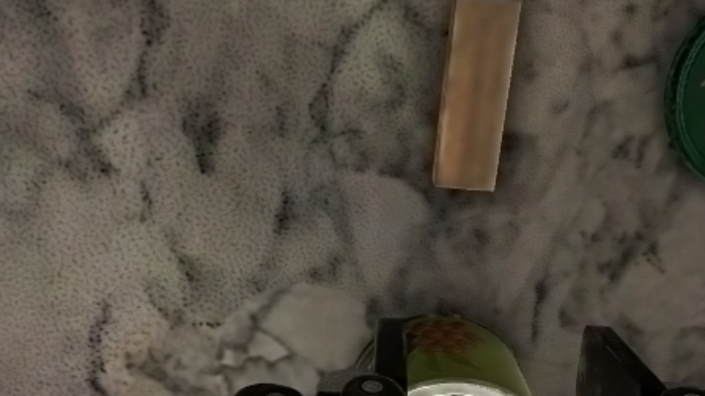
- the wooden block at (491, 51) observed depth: 0.243 meters
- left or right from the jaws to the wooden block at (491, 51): right
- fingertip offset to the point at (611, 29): 0.065 meters right; 0.090 meters up; 0.114 meters forward
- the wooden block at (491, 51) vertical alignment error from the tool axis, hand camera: 0.081 meters up
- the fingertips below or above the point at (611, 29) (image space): below
